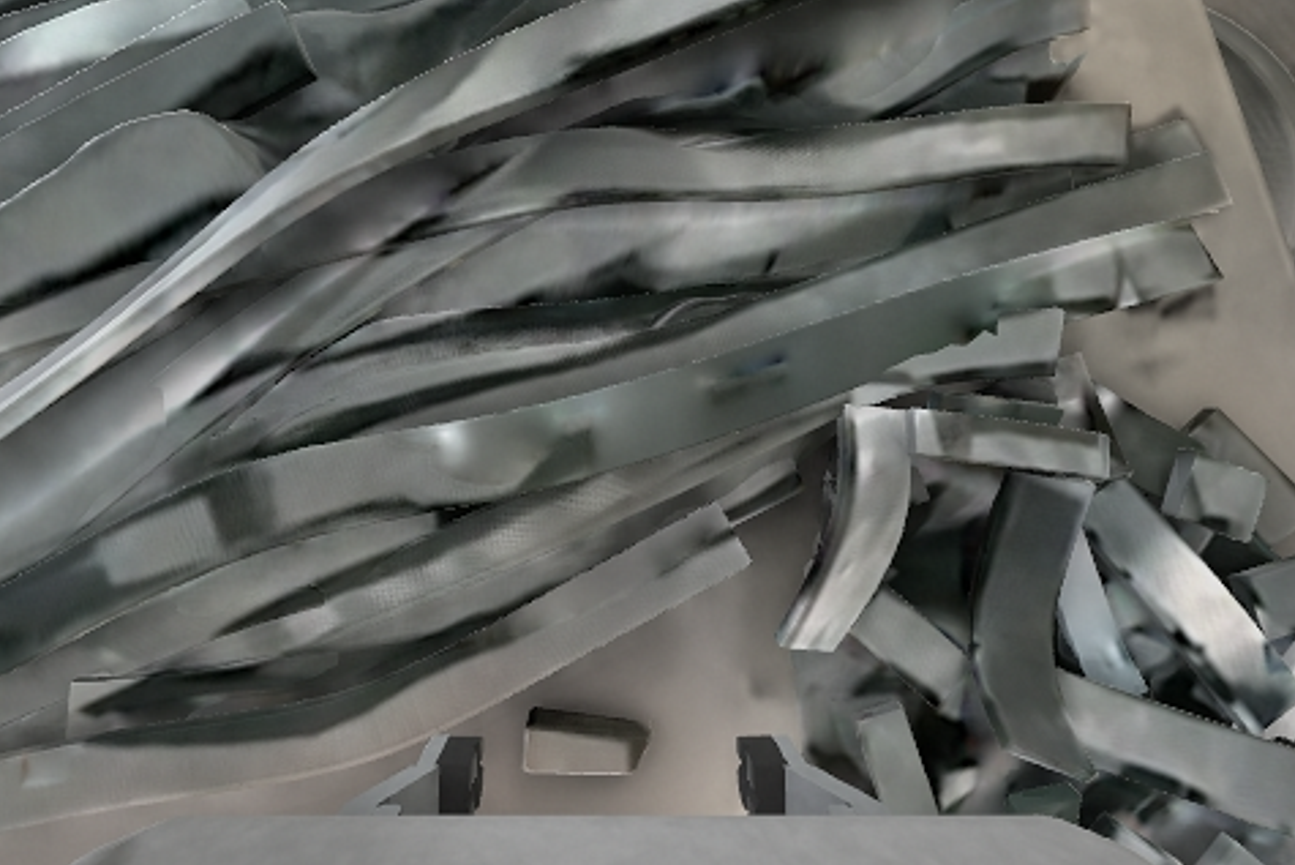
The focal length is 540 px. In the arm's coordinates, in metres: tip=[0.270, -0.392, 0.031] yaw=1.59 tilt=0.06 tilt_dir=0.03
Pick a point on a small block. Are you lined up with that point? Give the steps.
Small block: pixel (584, 746)
Going straight down, the gripper lands at: (604, 616)
Error right in the image ≈ -0.010 m
Error up in the image ≈ -0.053 m
Image right, in the arm's axes = (cos(yaw), sin(yaw)) = (cos(1.59), sin(1.59)) = (-0.019, 1.000)
Image up, in the arm's axes = (-sin(yaw), cos(yaw)) = (-1.000, -0.019)
Move = error right * image right + error up * image up = -0.010 * (-0.019, 1.000) + (-0.053) * (-1.000, -0.019) = (0.053, -0.009) m
Target = tip + move = (0.270, -0.392) + (0.053, -0.009) = (0.323, -0.401) m
Length of the move = sqrt(0.053^2 + (-0.009)^2) = 0.054 m
Lined up (within 0.02 m)? 0.054 >= 0.02, so no
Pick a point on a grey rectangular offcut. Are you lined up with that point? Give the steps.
Grey rectangular offcut: pixel (1015, 446)
Going straight down, the gripper lands at: (604, 616)
Error right in the image ≈ 0.166 m
Error up in the image ≈ 0.087 m
Image right, in the arm's axes = (cos(yaw), sin(yaw)) = (cos(1.59), sin(1.59)) = (-0.019, 1.000)
Image up, in the arm's axes = (-sin(yaw), cos(yaw)) = (-1.000, -0.019)
Move = error right * image right + error up * image up = 0.166 * (-0.019, 1.000) + 0.087 * (-1.000, -0.019) = (-0.090, 0.164) m
Target = tip + move = (0.270, -0.392) + (-0.090, 0.164) = (0.180, -0.228) m
Length of the move = sqrt((-0.090)^2 + 0.164^2) = 0.187 m
Lined up (within 0.02 m)? 0.187 >= 0.02, so no
